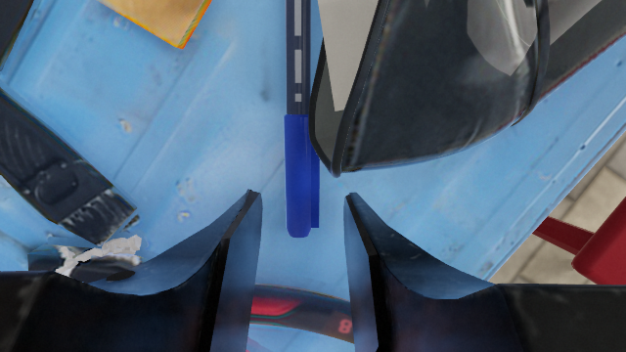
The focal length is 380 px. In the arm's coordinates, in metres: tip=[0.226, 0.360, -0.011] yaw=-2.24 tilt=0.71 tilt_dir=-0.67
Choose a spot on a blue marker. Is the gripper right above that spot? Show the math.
Blue marker: at (296, 35)
Where the gripper would land: (301, 183)
Offset right in the picture ≈ -0.003 m
Offset up in the picture ≈ 0.057 m
Picture right, in the arm's axes = (cos(yaw), sin(yaw)) = (cos(-2.24), sin(-2.24)) = (-0.620, -0.784)
Picture up, in the arm's axes = (-sin(yaw), cos(yaw)) = (0.784, -0.620)
Move = offset right × picture right + offset up × picture up = -0.003 × (-0.620, -0.784) + 0.057 × (0.784, -0.620) = (0.047, -0.033) m
Goal = tip + move = (0.226, 0.360) + (0.047, -0.033) = (0.273, 0.327) m
Distance to move = √(0.047² + (-0.033)²) = 0.057 m
Lined up (within 0.02 m)? 0.057 ≥ 0.02, so no
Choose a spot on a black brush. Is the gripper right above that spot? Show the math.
Black brush: at (62, 174)
Where the gripper would land: (301, 183)
Offset right in the picture ≈ -0.097 m
Offset up in the picture ≈ 0.002 m
Picture right, in the arm's axes = (cos(yaw), sin(yaw)) = (cos(-2.24), sin(-2.24)) = (-0.620, -0.784)
Picture up, in the arm's axes = (-sin(yaw), cos(yaw)) = (0.784, -0.620)
Move = offset right × picture right + offset up × picture up = -0.097 × (-0.620, -0.784) + 0.002 × (0.784, -0.620) = (0.062, 0.075) m
Goal = tip + move = (0.226, 0.360) + (0.062, 0.075) = (0.288, 0.435) m
Distance to move = √(0.062² + 0.075²) = 0.097 m
Lined up (within 0.02 m)? 0.097 ≥ 0.02, so no
